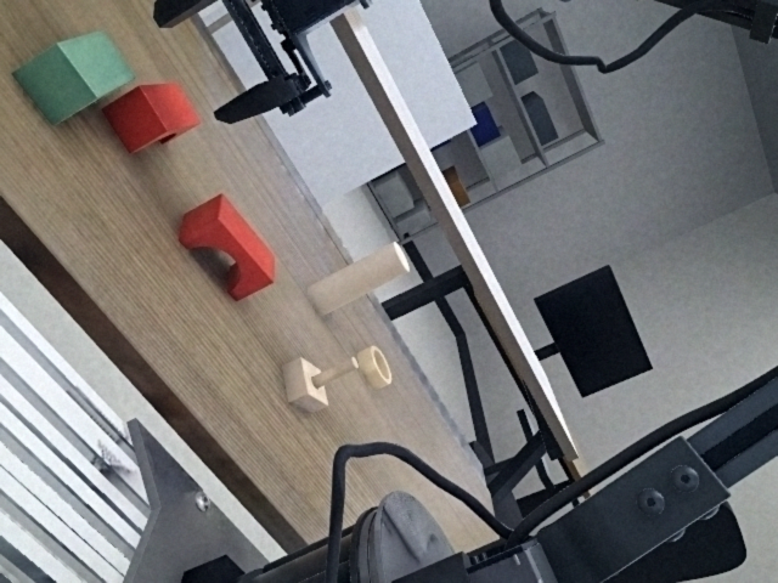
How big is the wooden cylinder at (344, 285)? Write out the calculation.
Physical size: about 9.3 cm
Edge pixels: (311, 303), (404, 255)
Apparent size = sqrt((404 - 311)^2 + (303 - 255)^2) = 105 px
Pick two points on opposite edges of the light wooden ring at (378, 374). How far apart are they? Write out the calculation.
Physical size: about 4.1 cm
Edge pixels: (364, 348), (383, 385)
Apparent size = sqrt((383 - 364)^2 + (385 - 348)^2) = 42 px
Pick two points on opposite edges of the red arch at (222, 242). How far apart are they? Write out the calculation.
Physical size: about 6.7 cm
Edge pixels: (194, 208), (260, 288)
Apparent size = sqrt((260 - 194)^2 + (288 - 208)^2) = 104 px
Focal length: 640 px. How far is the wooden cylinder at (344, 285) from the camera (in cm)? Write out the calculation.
Depth = focal length * physical size / apparent size = 640 * 9.3 / 105 = 56.7 cm
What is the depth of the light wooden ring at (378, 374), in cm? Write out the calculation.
Depth = focal length * physical size / apparent size = 640 * 4.1 / 42 = 62.5 cm
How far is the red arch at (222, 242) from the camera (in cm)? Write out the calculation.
Depth = focal length * physical size / apparent size = 640 * 6.7 / 104 = 41.2 cm
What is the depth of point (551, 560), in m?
0.229
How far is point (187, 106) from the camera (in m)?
0.429
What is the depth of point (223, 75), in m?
0.630
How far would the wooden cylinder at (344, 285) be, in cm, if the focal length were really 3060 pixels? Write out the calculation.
Depth = focal length * physical size / apparent size = 3060 * 9.3 / 105 = 271.0 cm
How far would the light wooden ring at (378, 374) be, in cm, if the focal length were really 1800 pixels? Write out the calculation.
Depth = focal length * physical size / apparent size = 1800 * 4.1 / 42 = 175.7 cm
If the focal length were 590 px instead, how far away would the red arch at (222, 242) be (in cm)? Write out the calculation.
Depth = focal length * physical size / apparent size = 590 * 6.7 / 104 = 38.0 cm
